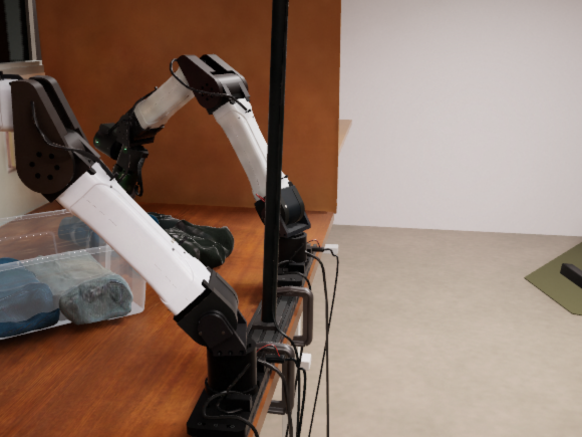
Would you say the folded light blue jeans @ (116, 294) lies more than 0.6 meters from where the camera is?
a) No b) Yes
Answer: b
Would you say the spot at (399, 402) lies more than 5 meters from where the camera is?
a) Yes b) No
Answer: b
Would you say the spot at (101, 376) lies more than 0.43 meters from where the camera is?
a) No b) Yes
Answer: b
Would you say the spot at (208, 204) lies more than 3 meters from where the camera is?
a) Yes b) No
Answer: b
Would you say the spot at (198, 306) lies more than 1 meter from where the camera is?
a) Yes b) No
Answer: b
